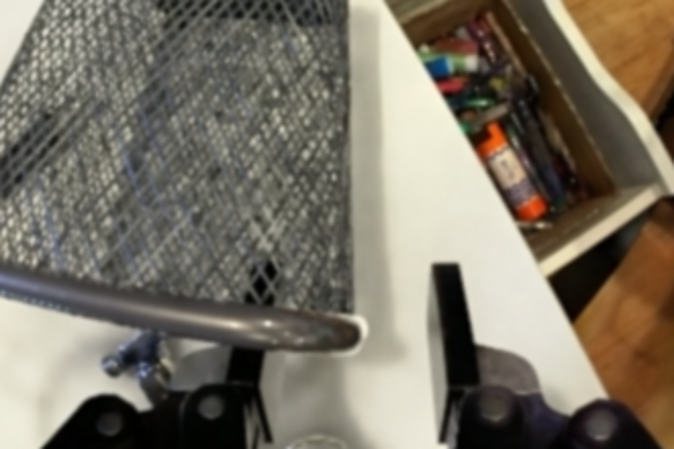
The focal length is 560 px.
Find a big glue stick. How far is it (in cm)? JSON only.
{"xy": [507, 164], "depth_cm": 50.8}
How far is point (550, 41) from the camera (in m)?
0.517
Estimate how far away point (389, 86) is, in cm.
18.6
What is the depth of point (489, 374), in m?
0.102
